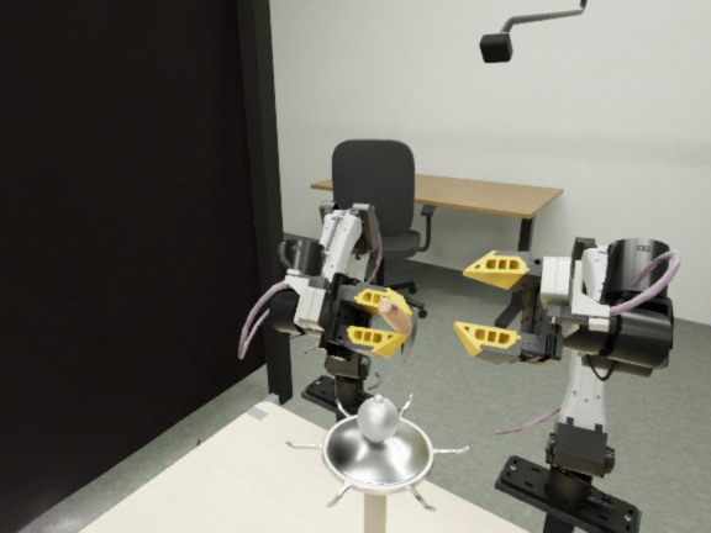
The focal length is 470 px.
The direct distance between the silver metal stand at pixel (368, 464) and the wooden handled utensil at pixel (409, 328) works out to 9.2 in.
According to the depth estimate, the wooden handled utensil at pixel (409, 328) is 22.0 in from the camera.
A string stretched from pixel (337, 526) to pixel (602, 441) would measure 16.7 in.
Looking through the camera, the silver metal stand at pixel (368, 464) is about 13.5 in away.
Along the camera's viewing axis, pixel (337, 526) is 29.5 in out.
